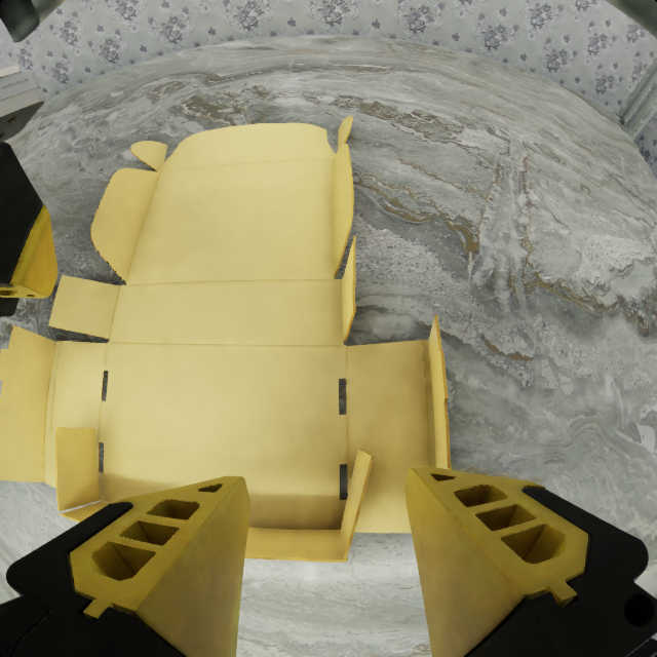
I want to know how far the yellow unfolded box seen at (257, 304) is from the surface at (196, 479). I need it in inches. -> about 4.1 in
From the camera, how far is the surface at (196, 479) (inches)? -> about 5.8 in
What is the distance between the camera and the surface at (529, 607) (inches)? -> about 1.0 in
